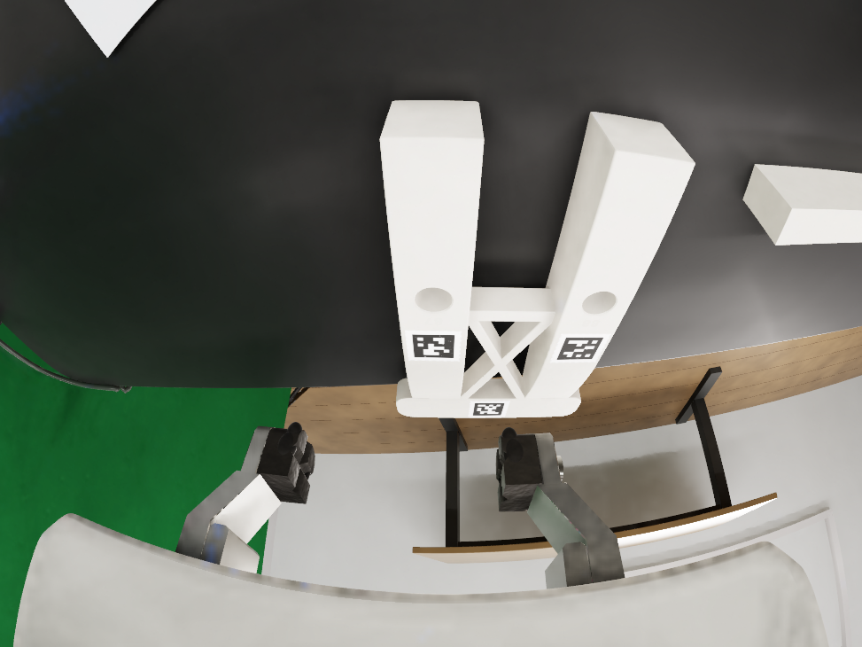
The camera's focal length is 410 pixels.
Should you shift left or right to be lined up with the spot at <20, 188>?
Left.

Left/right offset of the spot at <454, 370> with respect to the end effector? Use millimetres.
16 millimetres right.

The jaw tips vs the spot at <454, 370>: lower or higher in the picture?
Lower.

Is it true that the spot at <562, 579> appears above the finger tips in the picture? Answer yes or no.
No.

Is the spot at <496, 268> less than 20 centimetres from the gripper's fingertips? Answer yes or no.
Yes.

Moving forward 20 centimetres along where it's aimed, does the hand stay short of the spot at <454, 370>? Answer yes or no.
No.

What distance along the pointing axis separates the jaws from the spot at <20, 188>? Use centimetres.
8.2 centimetres.

